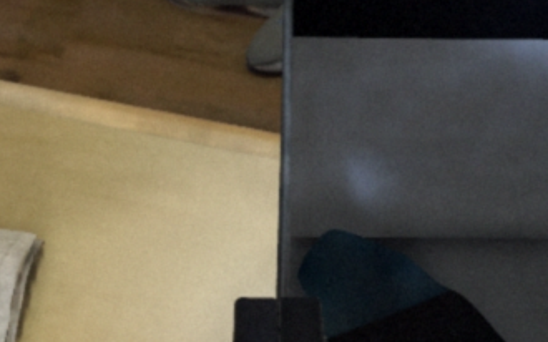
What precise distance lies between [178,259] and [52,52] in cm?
130.4

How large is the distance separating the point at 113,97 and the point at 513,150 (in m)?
1.330

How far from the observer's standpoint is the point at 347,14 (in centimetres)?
21.2

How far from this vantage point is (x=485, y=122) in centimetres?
24.2

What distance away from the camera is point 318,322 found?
14.2 centimetres

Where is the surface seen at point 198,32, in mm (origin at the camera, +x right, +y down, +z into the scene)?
(-144, -263, 1634)

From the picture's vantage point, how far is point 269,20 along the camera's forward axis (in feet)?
5.198

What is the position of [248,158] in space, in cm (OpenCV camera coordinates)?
(-1.3, -0.6, 41.8)

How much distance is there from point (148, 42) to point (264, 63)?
23.8cm

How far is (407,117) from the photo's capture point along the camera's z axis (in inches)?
9.49

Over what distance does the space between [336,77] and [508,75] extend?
0.151 ft

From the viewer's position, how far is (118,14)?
167.0 cm

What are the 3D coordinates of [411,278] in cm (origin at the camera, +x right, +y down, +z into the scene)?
(4.4, 3.5, 27.2)

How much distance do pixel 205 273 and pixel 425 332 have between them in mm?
136

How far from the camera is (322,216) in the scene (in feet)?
0.917

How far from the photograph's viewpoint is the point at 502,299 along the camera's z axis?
0.273 metres

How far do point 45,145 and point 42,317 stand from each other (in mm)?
100

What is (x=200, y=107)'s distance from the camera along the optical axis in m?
1.509
